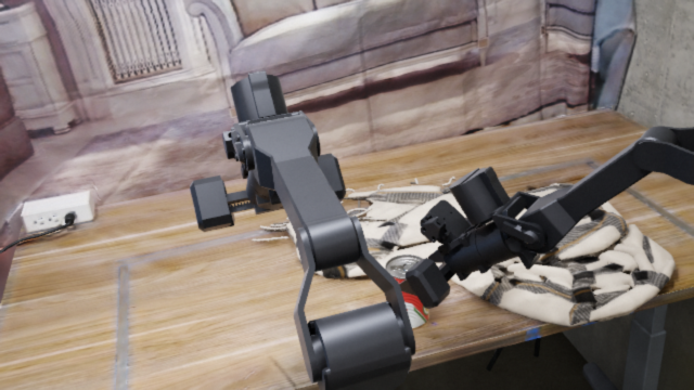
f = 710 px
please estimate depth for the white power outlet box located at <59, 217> 152 centimetres
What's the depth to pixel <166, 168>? 161 centimetres
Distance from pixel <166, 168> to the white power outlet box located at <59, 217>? 25 centimetres
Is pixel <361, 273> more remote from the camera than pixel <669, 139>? Yes
